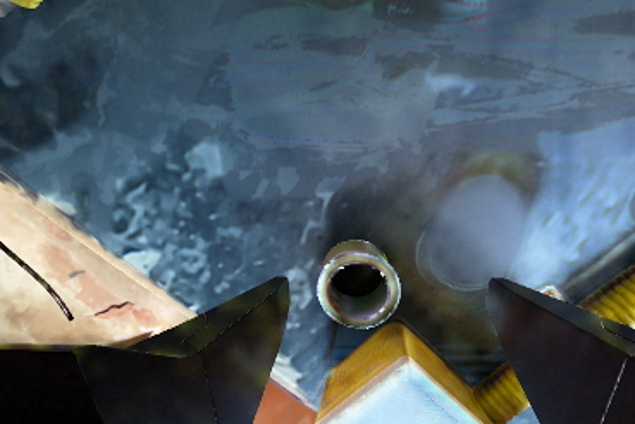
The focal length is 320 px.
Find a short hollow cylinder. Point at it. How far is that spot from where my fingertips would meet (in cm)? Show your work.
Where the fingertips would meet: at (388, 293), depth ≈ 11.1 cm
Short hollow cylinder: at (345, 311), depth ≈ 17.2 cm
Forward = object depth - fingertip depth = 17.2 - 11.1 = 6.1 cm
Right of the fingertips ≈ -1.6 cm
Down from the fingertips ≈ 1.7 cm
Total distance = √(forward² + right² + down²) = √(6.1² + (-1.6)² + 1.7²) = 6.5 cm
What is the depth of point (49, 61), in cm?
14.9
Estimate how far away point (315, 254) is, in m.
0.180
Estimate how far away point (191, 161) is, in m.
0.163
